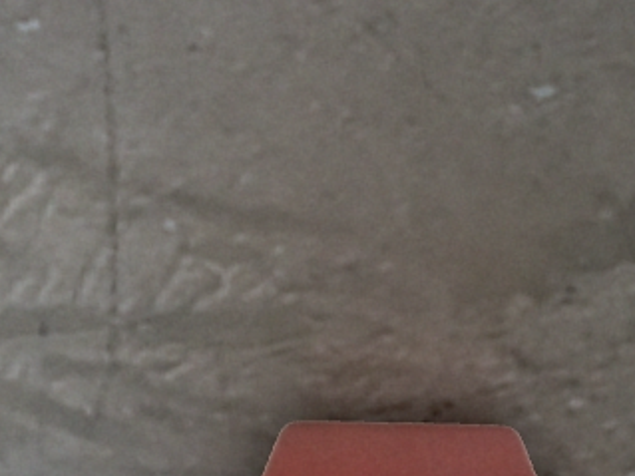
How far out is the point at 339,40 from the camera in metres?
0.10

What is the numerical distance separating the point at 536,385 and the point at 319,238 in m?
0.03

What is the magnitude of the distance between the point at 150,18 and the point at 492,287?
50 millimetres

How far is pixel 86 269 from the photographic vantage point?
107 mm

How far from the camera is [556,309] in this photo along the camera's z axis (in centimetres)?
10.2

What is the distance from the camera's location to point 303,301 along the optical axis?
4.12 inches

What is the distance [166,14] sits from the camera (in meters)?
0.10

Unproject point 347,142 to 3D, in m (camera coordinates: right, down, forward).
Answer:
(0.004, -0.011, 0.101)

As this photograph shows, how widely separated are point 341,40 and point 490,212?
26 millimetres

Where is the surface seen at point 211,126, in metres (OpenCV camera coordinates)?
(-0.012, -0.013, 0.103)

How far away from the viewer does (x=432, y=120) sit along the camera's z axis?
0.10 m

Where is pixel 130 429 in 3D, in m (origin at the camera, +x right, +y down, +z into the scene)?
(-0.024, 0.024, 0.109)

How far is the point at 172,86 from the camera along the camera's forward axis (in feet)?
0.34

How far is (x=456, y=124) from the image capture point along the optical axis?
10.0 centimetres

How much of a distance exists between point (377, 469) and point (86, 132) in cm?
5.2

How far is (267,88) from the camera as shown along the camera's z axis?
4.00 inches
